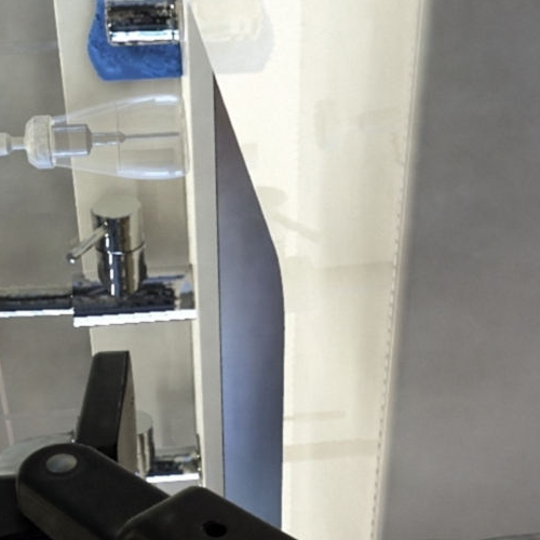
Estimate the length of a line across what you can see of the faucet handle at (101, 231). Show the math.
Real span ~ 4.9 cm
Edges: (97, 199), (104, 253)
Span in pixels = sqrt((104 - 97)**2 + (253 - 199)**2) = 54 px
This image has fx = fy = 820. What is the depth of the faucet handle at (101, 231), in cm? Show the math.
Distance from the camera = focal length * real span / span in pixels = 820 * 4.9 / 54 = 74.4 cm
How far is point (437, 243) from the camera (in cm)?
12.0
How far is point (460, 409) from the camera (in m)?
0.134
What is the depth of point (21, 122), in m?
0.740
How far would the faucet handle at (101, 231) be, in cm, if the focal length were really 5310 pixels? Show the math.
Distance from the camera = focal length * real span / span in pixels = 5310 * 4.9 / 54 = 481.8 cm
